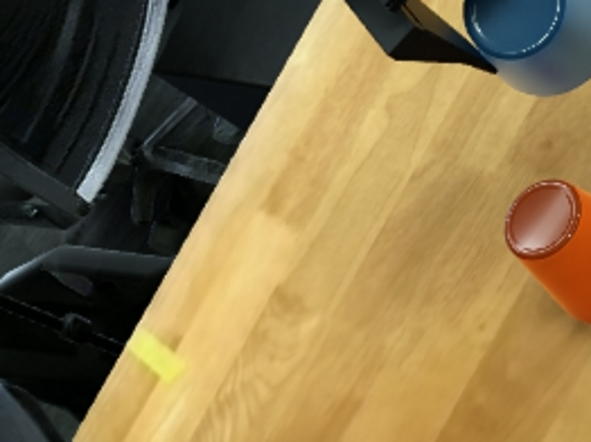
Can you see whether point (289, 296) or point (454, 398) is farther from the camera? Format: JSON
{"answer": "point (289, 296)"}
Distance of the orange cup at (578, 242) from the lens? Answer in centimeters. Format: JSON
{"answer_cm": 67.4}
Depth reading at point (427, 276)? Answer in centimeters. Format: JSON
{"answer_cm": 84.9}
